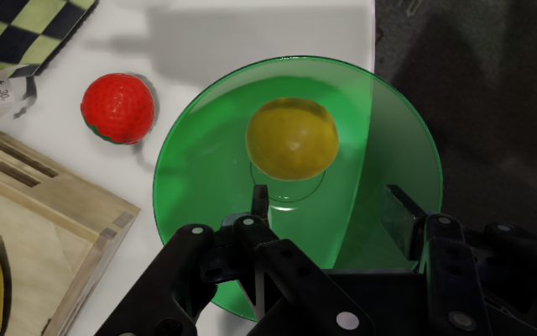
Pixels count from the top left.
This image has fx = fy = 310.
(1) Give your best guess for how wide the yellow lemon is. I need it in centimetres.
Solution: 5.8 cm.
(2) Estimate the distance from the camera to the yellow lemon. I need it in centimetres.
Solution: 18.4 cm.
